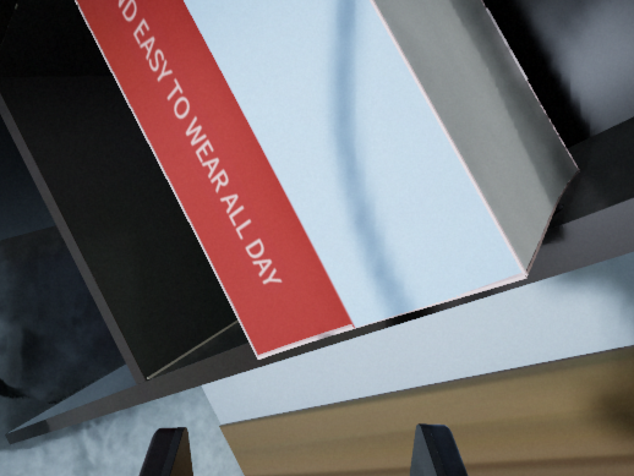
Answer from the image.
Input: teleop check: sideways distance from claw to the spot at pixel [282, 311] (cm)?
Output: Left 0.7 centimetres
Input: Compute the distance from the fingertips to the spot at pixel [432, 143].
A: 25.6 centimetres B: 8.3 centimetres C: 12.1 centimetres D: 17.6 centimetres
Output: B: 8.3 centimetres
Input: What side-to-side motion aligns the claw with the spot at pixel [277, 288] (cm)?
Output: Left 0.8 centimetres
Input: How far ahead along the tool axis is the spot at pixel [277, 288] from the TCP?
A: 3.4 centimetres B: 6.3 centimetres C: 1.8 centimetres D: 1.0 centimetres
Output: B: 6.3 centimetres
